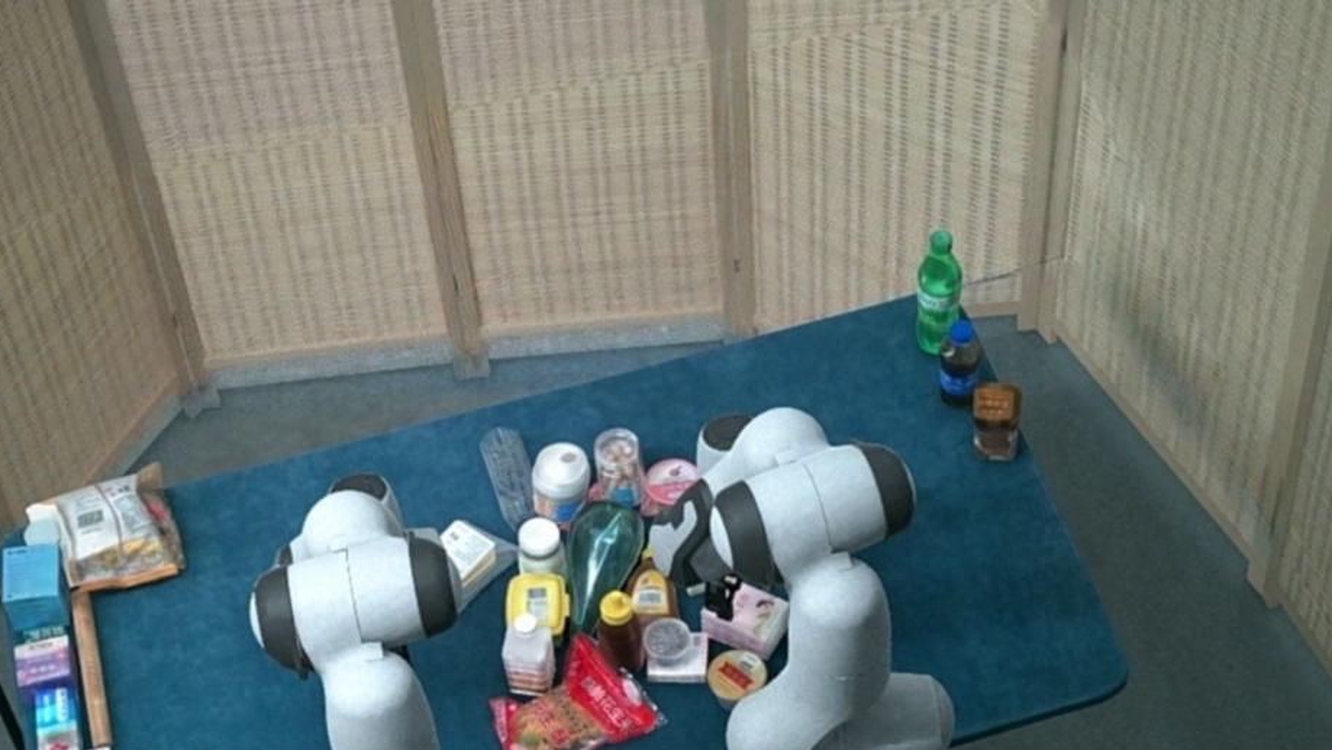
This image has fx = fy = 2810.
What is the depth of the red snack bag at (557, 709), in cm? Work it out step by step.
Actual span ≈ 18.5 cm
Edge pixels: (500, 737), (630, 674)
Apparent span = √((630 - 500)² + (737 - 674)²) = 144 px
Distance from the camera = focal length · actual span / apparent span = 2810 · 18.5 / 144 = 361.0 cm
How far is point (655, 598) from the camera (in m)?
3.671
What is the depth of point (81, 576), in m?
3.732
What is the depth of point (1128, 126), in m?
4.349
